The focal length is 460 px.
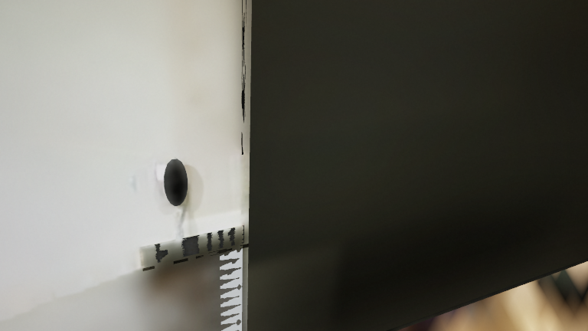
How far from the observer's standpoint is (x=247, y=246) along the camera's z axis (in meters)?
2.198

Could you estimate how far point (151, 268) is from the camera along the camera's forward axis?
6.614ft
